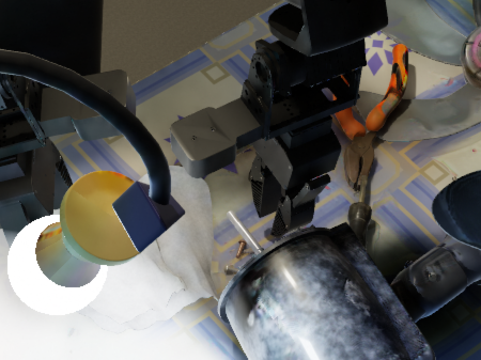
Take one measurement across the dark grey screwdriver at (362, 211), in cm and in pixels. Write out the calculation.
Real span ≈ 2.3 cm
Endpoints: (348, 209), (371, 213)
Span in the image = √((371 − 348)² + (213 − 209)²) = 23 px
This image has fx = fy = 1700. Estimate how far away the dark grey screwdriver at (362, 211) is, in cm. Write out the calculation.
Depth = focal length × real span / span in the image = 1700 × 2.3 / 23 = 170.0 cm
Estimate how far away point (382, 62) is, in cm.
185.0
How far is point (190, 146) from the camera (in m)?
1.48
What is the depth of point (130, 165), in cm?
173.5
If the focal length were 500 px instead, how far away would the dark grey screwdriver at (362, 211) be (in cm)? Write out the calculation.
Depth = focal length × real span / span in the image = 500 × 2.3 / 23 = 50.0 cm
